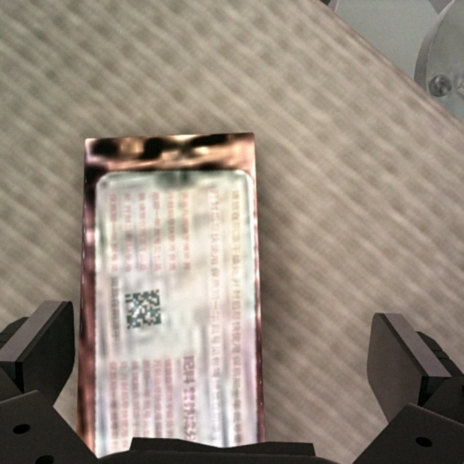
fingertip-to-point at (180, 280) displacement: left by 13 mm, up by 13 mm, forward by 6 mm
end-effector offset to the point at (253, 164): right by 9 mm, up by 47 mm, forward by 16 mm
the point at (167, 220) side-to-side offset from the gripper axis: left by 17 mm
camera depth of the point at (167, 220): 156 mm
